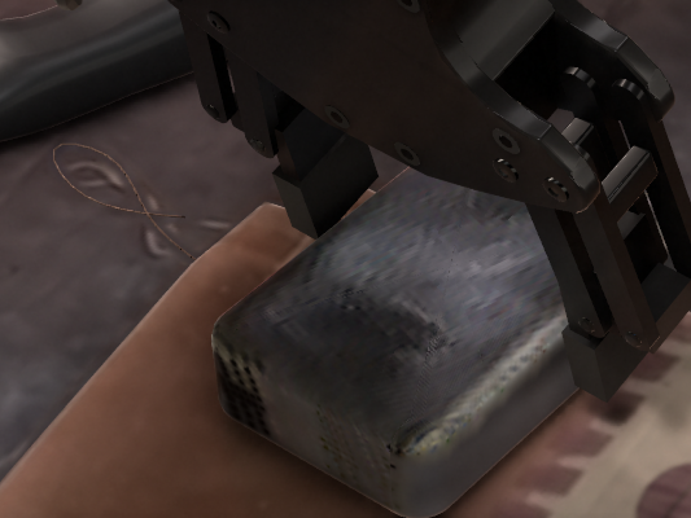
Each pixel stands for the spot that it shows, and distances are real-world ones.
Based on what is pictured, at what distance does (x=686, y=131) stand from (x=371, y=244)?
0.089 m

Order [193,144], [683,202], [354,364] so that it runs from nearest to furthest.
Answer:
[683,202] → [354,364] → [193,144]

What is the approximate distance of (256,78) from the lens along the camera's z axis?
0.446m

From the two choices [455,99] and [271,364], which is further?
[271,364]

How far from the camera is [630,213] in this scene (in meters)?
0.426

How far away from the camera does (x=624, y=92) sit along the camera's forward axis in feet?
1.305

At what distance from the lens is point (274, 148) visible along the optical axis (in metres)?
0.466

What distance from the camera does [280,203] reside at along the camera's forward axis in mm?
518

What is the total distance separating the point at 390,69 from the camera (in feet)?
1.317

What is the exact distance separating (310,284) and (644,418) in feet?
0.210

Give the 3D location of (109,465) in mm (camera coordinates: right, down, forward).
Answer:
(-42, 37, 463)

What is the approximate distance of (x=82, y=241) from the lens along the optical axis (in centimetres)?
51.2

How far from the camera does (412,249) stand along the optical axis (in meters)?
0.471

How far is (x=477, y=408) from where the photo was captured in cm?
44.3

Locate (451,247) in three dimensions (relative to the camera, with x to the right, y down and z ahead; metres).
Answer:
(0.019, -0.002, 0.470)

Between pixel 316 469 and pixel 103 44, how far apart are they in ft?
0.381

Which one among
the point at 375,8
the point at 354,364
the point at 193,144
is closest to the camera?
the point at 375,8

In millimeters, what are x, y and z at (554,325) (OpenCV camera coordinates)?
(36, 12, 455)

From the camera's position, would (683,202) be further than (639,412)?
No

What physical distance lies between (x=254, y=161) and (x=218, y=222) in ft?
0.063

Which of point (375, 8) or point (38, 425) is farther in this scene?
point (38, 425)

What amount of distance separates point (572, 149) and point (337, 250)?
90 mm

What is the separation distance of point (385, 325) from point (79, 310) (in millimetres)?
71
